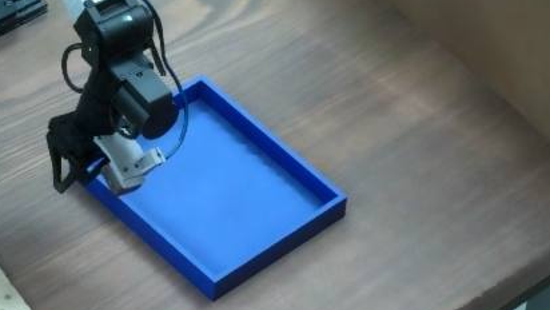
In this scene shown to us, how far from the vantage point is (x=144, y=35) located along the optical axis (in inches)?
159.40

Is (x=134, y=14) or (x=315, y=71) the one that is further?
(x=315, y=71)

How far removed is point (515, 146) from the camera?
4434mm

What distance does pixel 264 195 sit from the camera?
433.7 cm

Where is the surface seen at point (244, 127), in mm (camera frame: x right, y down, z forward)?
(-40, -36, 4397)

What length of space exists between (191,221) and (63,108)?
0.856 ft

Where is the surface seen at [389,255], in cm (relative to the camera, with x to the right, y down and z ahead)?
(14.7, 13.0, 428.7)

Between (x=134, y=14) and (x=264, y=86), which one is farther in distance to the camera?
(x=264, y=86)

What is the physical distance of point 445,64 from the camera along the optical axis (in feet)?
14.86

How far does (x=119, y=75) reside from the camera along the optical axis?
4047 mm

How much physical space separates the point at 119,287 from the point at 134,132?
25.7 centimetres

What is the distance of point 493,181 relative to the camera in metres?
4.39

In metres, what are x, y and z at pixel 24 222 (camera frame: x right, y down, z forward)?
(-0.323, 0.087, 4.285)

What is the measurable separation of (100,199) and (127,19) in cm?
35.9

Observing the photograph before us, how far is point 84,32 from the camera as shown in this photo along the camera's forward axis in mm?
4036

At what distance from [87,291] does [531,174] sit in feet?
2.06

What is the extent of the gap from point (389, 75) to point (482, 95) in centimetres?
13.0

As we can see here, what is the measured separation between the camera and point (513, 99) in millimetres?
4475

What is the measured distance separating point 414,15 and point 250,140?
330mm

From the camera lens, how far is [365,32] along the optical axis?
456.0 cm
